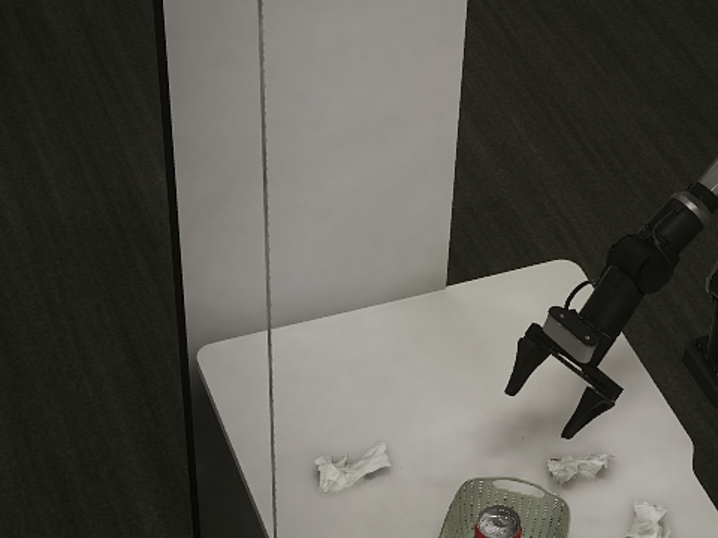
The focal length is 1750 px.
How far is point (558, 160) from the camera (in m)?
3.982
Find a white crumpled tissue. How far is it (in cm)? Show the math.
Position in the image: (371, 459)
Edges: (320, 476), (388, 460)
Size in the image = √((388 - 320)² + (476 - 460)²) = 70 px
Real size ≈ 9.2 cm
Distance from the camera = focal length × real size / size in the image = 1750 × 9.2 / 70 = 230.0 cm
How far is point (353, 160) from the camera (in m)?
2.339
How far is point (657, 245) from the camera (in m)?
2.088
